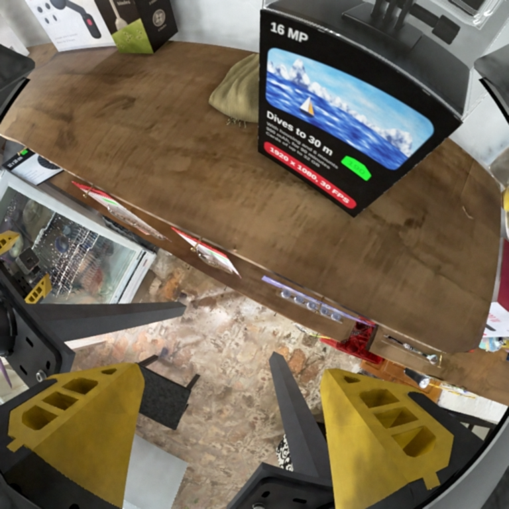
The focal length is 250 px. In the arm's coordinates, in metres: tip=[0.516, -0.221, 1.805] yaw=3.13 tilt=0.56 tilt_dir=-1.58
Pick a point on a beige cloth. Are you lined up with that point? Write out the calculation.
Beige cloth: pixel (236, 104)
Spot straight below the gripper: (253, 299)
Gap right in the image ≈ -0.006 m
Gap up in the image ≈ 0.200 m
Image right, in the arm's axes = (cos(yaw), sin(yaw)) = (cos(3.13), sin(3.13)) = (-1.000, 0.012)
Image up, in the arm's axes = (-sin(yaw), cos(yaw)) = (-0.012, -1.000)
Move = gap right · image right + gap up · image up = -0.006 · (-1.000, 0.012) + 0.200 · (-0.012, -1.000) = (0.004, -0.200) m
New position = tip + move = (0.516, -0.221) + (0.004, -0.200) = (0.520, -0.421) m
Length of the move = √(0.004² + (-0.200)²) = 0.200 m
Lined up (within 0.02 m)? 0.200 ≥ 0.02, so no
